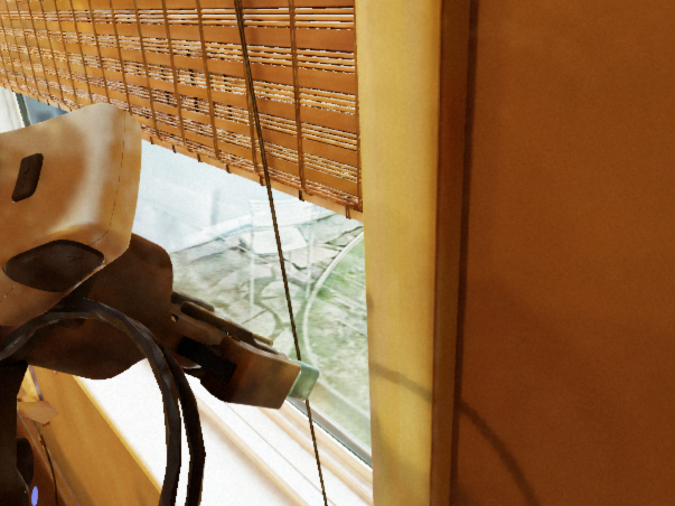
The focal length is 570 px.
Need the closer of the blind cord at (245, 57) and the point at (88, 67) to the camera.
blind cord at (245, 57)
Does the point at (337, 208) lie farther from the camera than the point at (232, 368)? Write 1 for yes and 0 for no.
1
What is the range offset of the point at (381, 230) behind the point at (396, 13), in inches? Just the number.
1.6
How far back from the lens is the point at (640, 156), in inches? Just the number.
6.4
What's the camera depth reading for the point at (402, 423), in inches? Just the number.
10.7
